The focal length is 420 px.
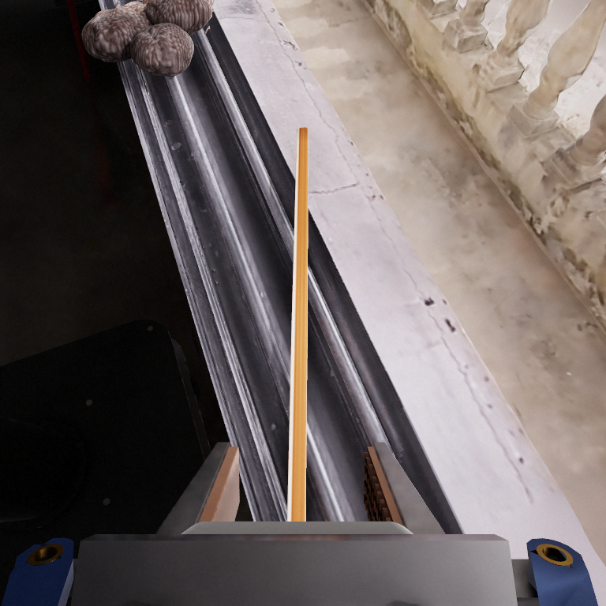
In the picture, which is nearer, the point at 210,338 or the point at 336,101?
the point at 210,338

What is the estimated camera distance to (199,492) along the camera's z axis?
0.363 feet

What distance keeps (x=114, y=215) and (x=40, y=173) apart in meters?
0.371

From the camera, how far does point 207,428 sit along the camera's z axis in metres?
1.200

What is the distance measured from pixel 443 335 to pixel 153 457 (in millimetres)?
735

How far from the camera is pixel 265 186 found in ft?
0.814

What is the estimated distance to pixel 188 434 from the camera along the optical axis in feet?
2.722

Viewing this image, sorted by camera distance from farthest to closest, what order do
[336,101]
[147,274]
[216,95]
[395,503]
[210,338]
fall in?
1. [336,101]
2. [147,274]
3. [216,95]
4. [210,338]
5. [395,503]

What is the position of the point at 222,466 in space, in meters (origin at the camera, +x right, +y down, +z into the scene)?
(-0.024, 0.049, 0.126)

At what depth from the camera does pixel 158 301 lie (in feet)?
4.490

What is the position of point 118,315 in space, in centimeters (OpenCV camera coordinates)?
(-58.8, 3.9, 134.8)

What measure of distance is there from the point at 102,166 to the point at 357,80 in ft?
3.553

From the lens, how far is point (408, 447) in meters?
0.198

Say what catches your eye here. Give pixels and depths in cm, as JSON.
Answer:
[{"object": "thin brown wooden stick", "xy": [296, 469], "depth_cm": 17.8}]

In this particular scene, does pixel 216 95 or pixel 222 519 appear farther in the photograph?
pixel 216 95

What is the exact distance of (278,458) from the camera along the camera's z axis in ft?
0.660

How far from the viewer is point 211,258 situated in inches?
9.74

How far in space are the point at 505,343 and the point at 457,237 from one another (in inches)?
15.36
